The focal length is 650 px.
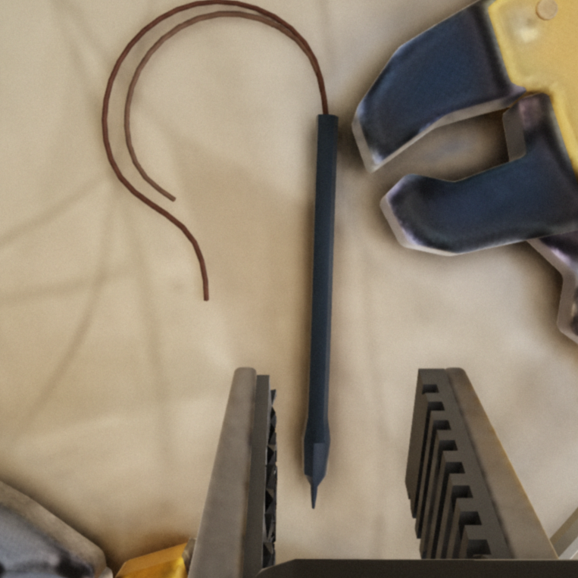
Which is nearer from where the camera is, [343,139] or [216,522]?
[216,522]

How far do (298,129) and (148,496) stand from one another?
8.3cm

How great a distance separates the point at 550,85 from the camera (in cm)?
11.7

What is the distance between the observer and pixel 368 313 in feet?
0.443

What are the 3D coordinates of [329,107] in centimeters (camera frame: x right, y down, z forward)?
(0.8, -3.7, 13.3)

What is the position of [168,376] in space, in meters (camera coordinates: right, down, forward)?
(-0.025, 0.018, 0.136)

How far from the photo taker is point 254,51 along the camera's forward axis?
0.133m

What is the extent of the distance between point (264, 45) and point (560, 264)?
74 mm

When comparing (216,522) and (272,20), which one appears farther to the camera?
(272,20)

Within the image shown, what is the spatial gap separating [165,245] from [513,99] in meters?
0.074

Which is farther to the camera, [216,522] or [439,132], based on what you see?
[439,132]

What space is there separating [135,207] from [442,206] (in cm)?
6.2

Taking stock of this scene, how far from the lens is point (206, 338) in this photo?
135mm

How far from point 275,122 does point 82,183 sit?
1.65 inches

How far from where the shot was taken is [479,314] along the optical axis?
135mm

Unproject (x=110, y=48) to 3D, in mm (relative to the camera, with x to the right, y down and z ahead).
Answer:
(-37, -50, 133)

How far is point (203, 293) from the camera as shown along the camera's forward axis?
0.135m

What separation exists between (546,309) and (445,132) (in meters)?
0.043

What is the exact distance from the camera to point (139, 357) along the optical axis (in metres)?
0.136

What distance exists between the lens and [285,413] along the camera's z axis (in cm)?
13.6

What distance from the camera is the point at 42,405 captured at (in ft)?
0.446
